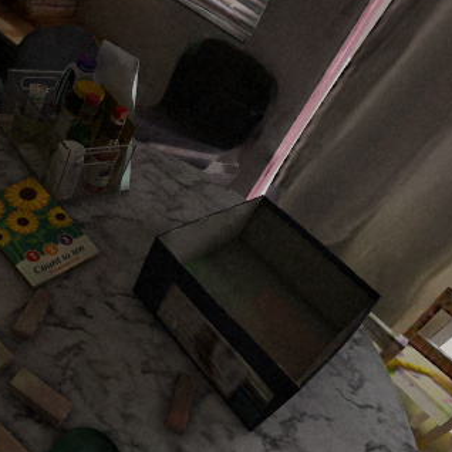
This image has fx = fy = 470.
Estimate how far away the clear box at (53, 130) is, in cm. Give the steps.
Real size ≈ 28.8 cm
Endpoints: (5, 85), (116, 188)
Apparent size = √((116 - 5)² + (188 - 85)²) = 151 px
Depth = focal length × real size / apparent size = 470 × 28.8 / 151 = 89.6 cm
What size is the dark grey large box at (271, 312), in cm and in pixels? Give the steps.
Real size ≈ 28.9 cm
Endpoints: (193, 221), (320, 369)
Apparent size = √((320 - 193)² + (369 - 221)²) = 195 px
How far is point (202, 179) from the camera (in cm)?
109.0
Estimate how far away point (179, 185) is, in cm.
103.6
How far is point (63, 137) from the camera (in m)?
0.890
